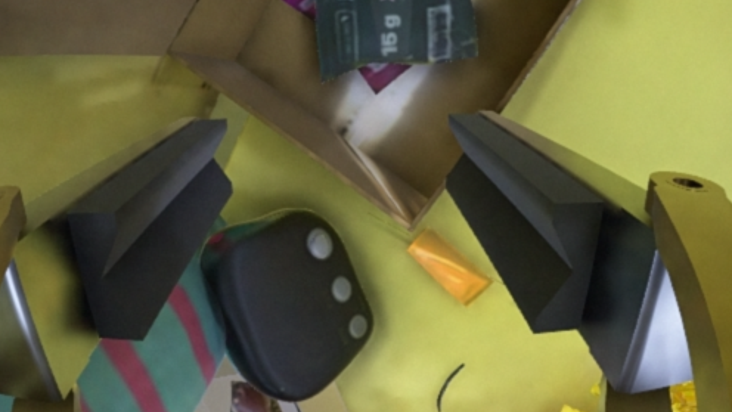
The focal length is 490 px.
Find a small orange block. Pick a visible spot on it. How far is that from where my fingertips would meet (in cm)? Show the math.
Where the fingertips would meet: at (338, 148), depth ≈ 12.9 cm
Small orange block: at (428, 241), depth ≈ 20.5 cm
Ahead = object depth − fingertip depth = 20.5 − 12.9 = 7.6 cm
Right of the fingertips ≈ 3.6 cm
Down from the fingertips ≈ 3.0 cm
Total distance = √(ahead² + right² + down²) = √(7.6² + 3.6² + 3.0²) = 8.9 cm
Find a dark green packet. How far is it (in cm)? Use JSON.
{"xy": [349, 27], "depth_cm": 18.0}
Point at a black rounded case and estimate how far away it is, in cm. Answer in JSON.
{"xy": [267, 307], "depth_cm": 18.2}
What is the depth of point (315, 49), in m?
0.195
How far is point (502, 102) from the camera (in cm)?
14.5
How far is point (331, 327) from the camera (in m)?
0.199
